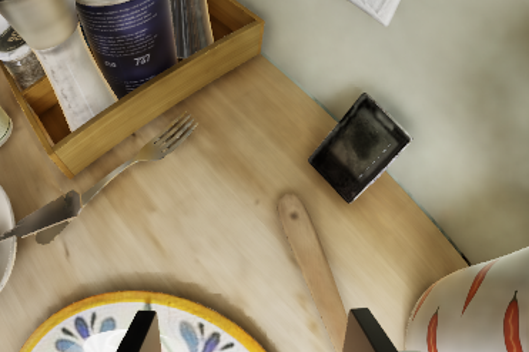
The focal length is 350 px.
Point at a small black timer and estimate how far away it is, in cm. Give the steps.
Pixel: (345, 171)
Opposite edges: (335, 125), (382, 172)
Size in pixels = √((382 − 335)² + (172 − 125)²) = 66 px
True size ≈ 6.0 cm
Depth = focal length × true size ÷ size in pixels = 350 × 6.0 ÷ 66 = 31.8 cm
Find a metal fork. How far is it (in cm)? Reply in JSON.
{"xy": [147, 154], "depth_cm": 34.2}
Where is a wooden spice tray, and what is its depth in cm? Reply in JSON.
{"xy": [119, 123], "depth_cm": 32.5}
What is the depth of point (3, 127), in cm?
33.3
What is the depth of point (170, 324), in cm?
27.5
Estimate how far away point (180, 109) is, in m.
0.368
